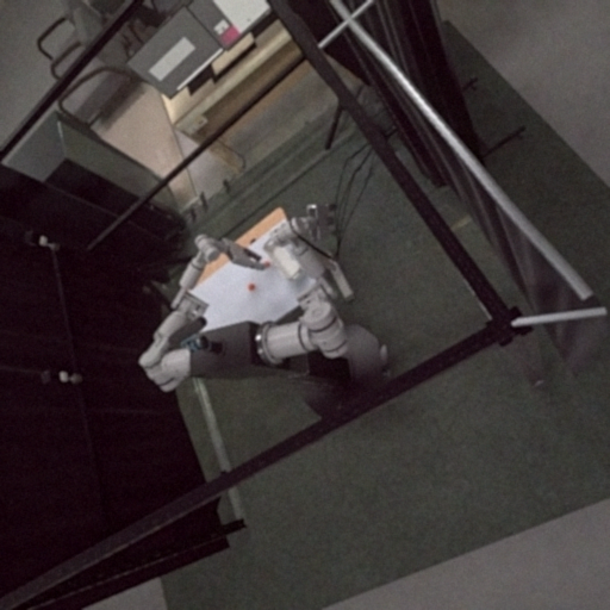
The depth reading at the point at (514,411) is 2.31 m.
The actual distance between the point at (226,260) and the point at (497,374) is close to 1.69 m.
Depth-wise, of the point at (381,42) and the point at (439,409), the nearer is the point at (381,42).
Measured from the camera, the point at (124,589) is 2.21 m away.
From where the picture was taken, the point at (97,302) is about 3.18 m away.
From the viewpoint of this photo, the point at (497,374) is 2.39 m away.
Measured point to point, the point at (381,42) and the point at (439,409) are 1.97 m apart.
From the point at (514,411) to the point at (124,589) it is 2.22 m.
